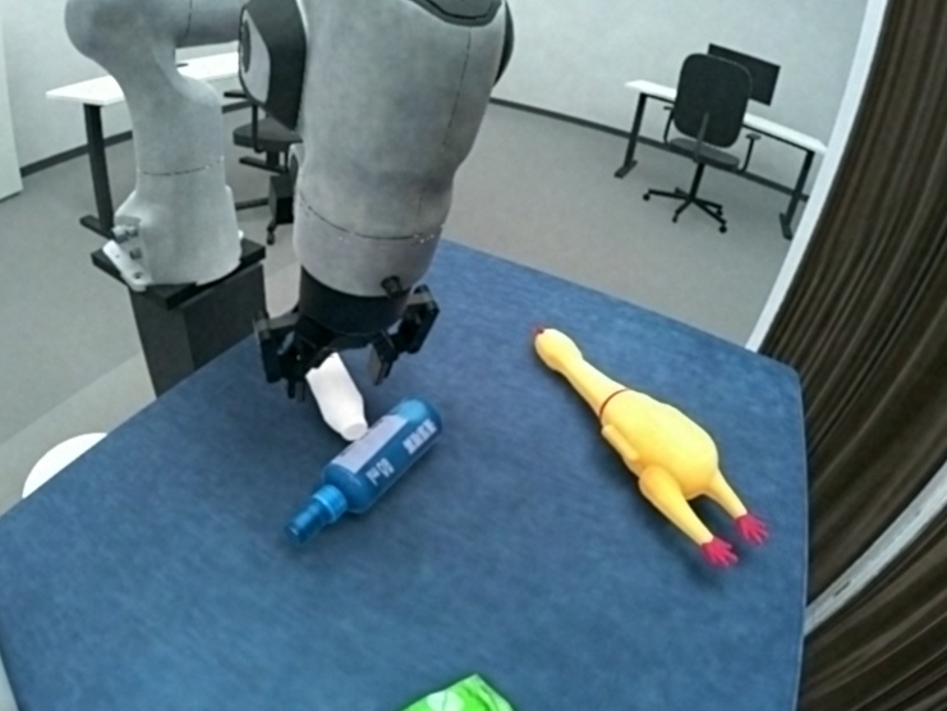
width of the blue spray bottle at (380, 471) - 4.2 centimetres
